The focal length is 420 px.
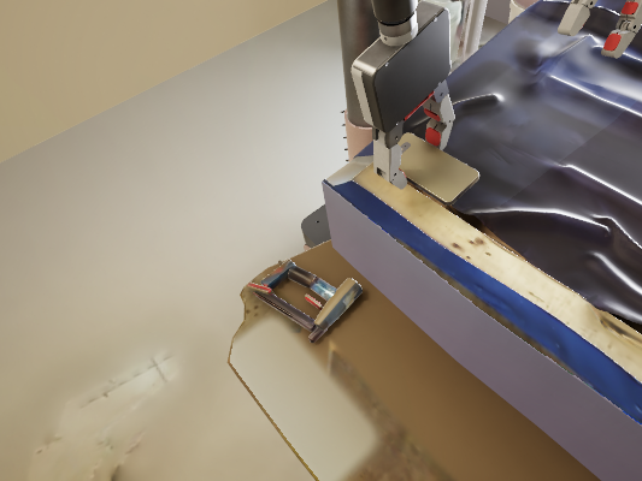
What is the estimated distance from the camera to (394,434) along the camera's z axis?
2.614ft

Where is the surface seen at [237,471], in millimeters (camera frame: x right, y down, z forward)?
(-308, 860, 1570)

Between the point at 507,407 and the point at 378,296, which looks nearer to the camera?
the point at 507,407

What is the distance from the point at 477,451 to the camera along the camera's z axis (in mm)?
765

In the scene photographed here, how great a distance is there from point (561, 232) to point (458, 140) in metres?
0.292

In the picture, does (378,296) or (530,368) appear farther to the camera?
(378,296)

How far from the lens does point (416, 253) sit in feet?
2.438

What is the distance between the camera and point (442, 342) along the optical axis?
0.863 meters

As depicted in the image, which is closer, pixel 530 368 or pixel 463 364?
pixel 530 368

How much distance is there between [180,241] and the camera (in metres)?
2.253

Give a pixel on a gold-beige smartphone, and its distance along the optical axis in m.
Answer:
[447,168], 0.724 m

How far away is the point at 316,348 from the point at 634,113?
0.815m

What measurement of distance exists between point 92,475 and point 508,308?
5.632 feet

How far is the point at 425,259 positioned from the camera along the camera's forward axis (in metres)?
0.734

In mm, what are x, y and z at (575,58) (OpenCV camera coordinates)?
(591, -424, 990)

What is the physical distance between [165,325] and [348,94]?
4.453ft

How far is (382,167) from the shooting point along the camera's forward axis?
2.266 ft

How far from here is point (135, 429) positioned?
170.6cm
